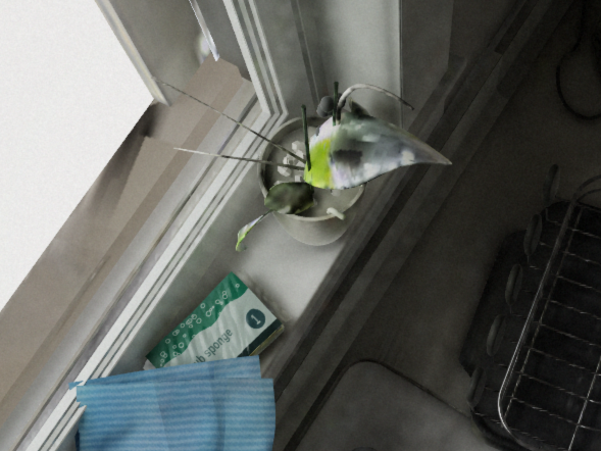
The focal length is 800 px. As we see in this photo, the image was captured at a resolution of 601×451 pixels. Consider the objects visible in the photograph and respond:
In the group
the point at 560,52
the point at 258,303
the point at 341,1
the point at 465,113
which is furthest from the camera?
the point at 560,52

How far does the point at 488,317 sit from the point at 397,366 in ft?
0.400

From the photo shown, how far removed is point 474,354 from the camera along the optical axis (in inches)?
37.04

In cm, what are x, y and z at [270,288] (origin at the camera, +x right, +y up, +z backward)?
(-2.8, -5.9, -75.0)

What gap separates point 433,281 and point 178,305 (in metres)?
0.381

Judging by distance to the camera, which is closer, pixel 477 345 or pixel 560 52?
pixel 477 345

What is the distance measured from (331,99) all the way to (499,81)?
563 millimetres

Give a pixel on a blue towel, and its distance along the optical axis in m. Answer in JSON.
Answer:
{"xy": [169, 449], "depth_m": 0.688}

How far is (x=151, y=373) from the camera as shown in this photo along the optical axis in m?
0.687

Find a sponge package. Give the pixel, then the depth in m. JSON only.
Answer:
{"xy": [244, 327], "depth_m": 0.716}

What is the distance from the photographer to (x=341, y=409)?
0.945m

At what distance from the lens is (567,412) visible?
35.69 inches

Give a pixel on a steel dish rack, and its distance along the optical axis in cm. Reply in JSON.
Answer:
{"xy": [583, 304], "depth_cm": 94.5}

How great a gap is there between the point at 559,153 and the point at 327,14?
0.497m

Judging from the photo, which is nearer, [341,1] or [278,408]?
[341,1]

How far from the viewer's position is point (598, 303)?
944mm

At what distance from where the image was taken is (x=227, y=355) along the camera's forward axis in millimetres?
710

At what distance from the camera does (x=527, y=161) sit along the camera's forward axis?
3.406ft

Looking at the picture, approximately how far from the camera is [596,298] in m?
0.946

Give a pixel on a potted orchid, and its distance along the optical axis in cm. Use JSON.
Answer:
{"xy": [322, 204], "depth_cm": 66.7}

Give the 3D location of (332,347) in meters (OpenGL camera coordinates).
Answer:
(0.038, -0.150, -0.980)
